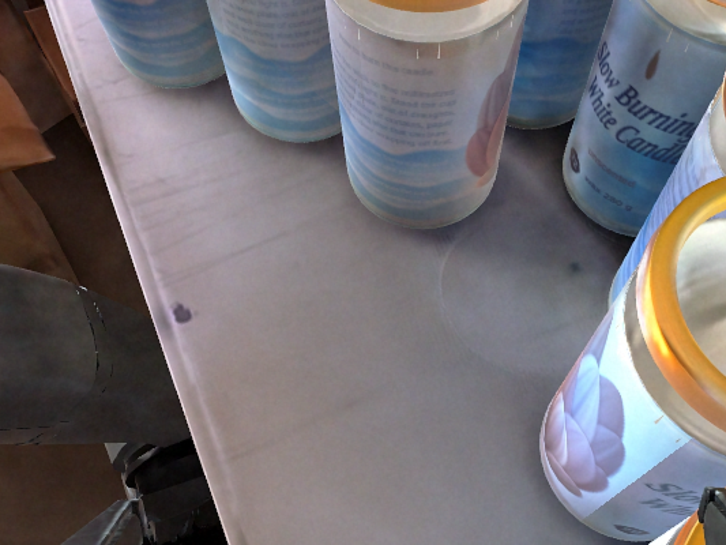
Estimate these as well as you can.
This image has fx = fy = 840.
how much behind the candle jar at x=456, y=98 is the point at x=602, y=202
6.8 centimeters.

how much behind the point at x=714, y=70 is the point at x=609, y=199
8.0 centimeters.

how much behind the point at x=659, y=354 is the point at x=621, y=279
13.3 centimeters.

